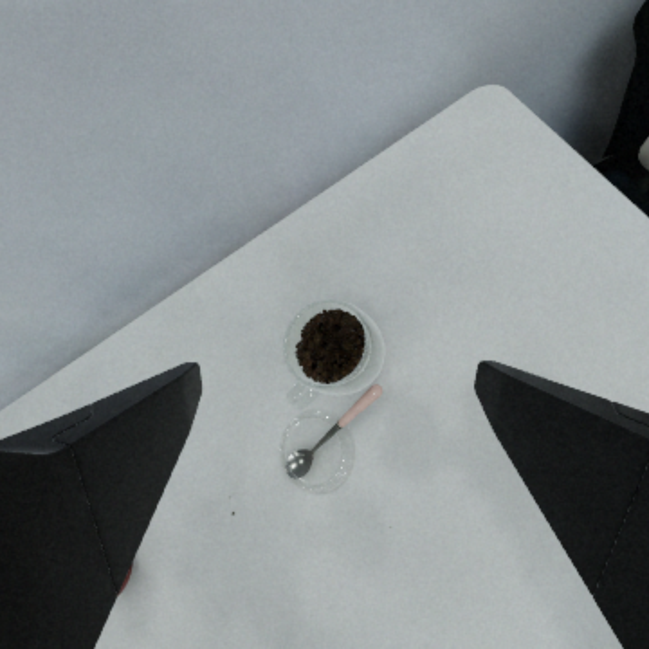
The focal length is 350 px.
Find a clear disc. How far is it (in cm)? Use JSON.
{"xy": [296, 435], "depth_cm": 40.2}
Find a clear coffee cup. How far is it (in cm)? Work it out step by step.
Position in the image: (348, 384)
Opposite edges: (285, 362), (380, 333)
Apparent size = sqrt((380 - 285)^2 + (362 - 333)^2) = 99 px
True size ≈ 9.8 cm
Distance from the camera = focal length * true size / apparent size = 350 * 9.8 / 99 = 34.6 cm
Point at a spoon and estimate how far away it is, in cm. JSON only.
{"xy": [298, 460], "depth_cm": 39.0}
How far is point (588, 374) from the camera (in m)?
0.305
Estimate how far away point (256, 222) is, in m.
0.515
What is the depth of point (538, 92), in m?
0.495
